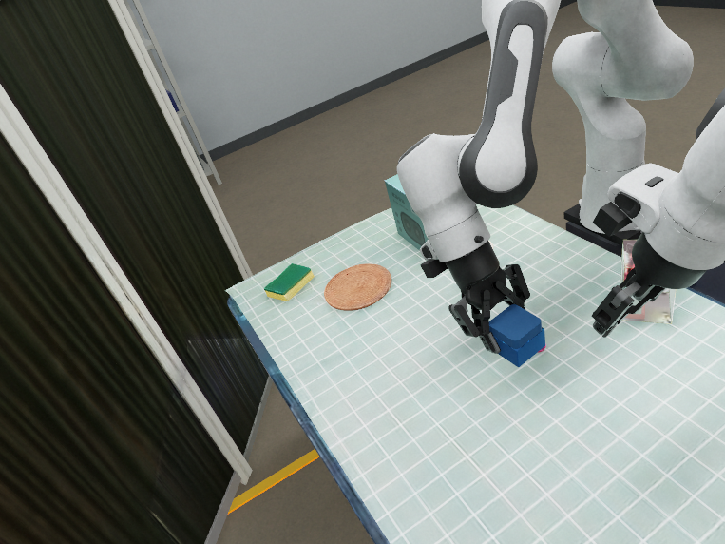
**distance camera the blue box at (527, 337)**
around 31.6 inches

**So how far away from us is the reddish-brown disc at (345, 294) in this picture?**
around 47.2 inches

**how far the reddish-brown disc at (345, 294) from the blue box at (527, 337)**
around 19.4 inches

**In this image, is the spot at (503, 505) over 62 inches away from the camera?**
no

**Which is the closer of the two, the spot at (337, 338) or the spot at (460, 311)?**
the spot at (460, 311)

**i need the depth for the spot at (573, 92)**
around 40.4 inches

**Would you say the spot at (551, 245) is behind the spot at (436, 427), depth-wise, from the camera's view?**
yes

